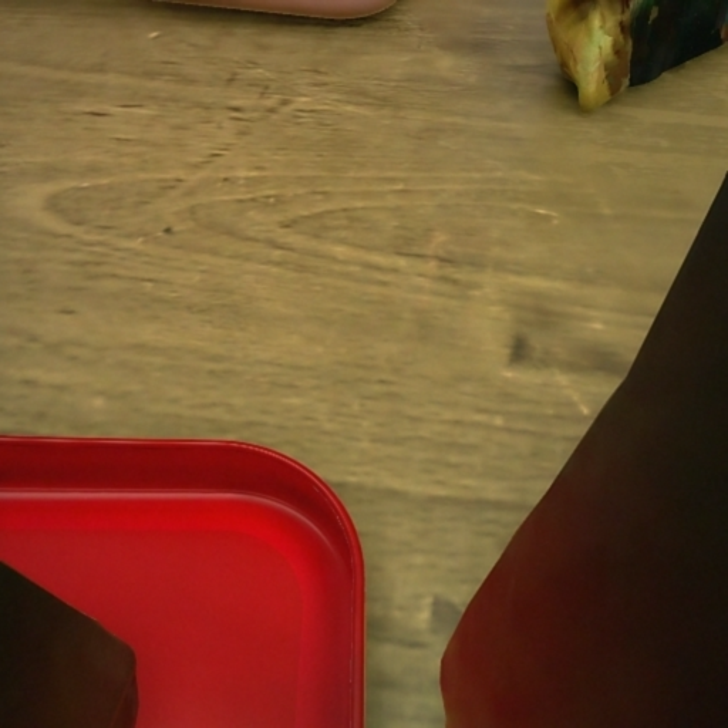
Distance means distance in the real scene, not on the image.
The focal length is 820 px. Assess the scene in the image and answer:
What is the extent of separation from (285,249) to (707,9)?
137 mm

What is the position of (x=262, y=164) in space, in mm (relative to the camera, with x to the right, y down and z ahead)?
(-25, -49, 201)

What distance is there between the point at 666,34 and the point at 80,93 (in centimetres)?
15.7

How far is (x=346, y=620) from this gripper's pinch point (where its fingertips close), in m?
0.040

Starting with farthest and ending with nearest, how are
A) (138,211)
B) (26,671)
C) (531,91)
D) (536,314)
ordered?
(531,91), (138,211), (536,314), (26,671)

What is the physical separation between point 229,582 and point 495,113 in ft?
0.472

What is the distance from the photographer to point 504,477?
13.9 cm

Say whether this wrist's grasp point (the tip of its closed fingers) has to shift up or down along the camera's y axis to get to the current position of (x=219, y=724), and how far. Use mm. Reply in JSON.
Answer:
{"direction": "down", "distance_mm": 23}

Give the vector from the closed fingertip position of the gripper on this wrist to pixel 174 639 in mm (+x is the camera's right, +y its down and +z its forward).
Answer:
(-20, 14, 36)

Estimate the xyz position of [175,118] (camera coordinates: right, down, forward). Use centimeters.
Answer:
(-4.9, -6.4, 21.5)

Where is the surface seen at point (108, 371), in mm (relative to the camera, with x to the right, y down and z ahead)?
(-48, 1, 156)

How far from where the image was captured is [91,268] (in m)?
0.176

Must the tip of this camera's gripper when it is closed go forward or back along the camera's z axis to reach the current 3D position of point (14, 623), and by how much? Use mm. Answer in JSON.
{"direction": "back", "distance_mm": 28}

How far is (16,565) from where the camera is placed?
12.8 centimetres

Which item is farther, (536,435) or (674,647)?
(536,435)

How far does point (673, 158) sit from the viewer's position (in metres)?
0.200

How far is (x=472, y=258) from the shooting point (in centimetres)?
17.6

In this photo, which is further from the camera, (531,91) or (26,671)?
(531,91)

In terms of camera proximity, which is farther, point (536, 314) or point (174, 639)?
point (536, 314)

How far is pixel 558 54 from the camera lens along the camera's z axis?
0.212m

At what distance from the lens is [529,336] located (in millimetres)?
161

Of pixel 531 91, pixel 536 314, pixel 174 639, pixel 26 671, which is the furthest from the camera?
pixel 531 91

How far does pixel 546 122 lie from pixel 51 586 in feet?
0.523

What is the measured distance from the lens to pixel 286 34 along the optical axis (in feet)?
0.804

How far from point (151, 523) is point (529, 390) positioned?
2.78 inches

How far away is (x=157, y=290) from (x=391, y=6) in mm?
139

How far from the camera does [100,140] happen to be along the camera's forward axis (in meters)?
0.209
